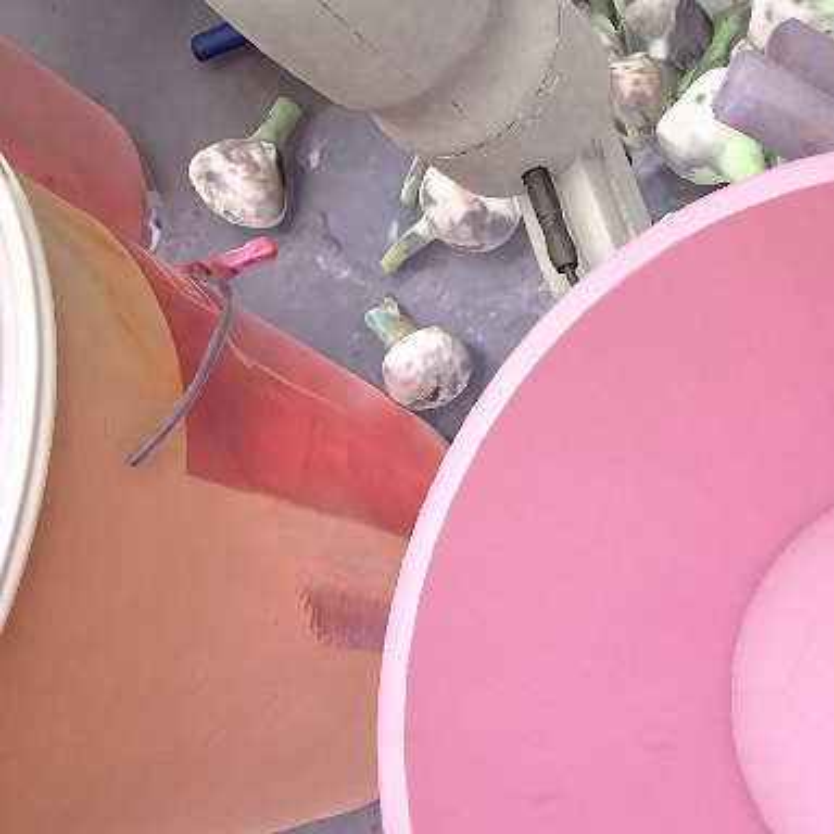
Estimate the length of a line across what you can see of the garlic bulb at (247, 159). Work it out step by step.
Physical size ≈ 5.5 cm
Endpoints: (199, 152), (284, 165)
Size in pixels = √((284 - 199)² + (165 - 152)²) = 86 px
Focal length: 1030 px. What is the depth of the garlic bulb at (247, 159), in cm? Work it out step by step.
Distance = focal length · physical size / size in pixels = 1030 · 5.5 / 86 = 65.9 cm
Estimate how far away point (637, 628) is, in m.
0.433
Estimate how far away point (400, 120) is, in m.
0.381
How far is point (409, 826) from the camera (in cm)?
29.6
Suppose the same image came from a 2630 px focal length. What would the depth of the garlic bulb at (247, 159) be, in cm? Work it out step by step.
Distance = focal length · physical size / size in pixels = 2630 · 5.5 / 86 = 168.2 cm
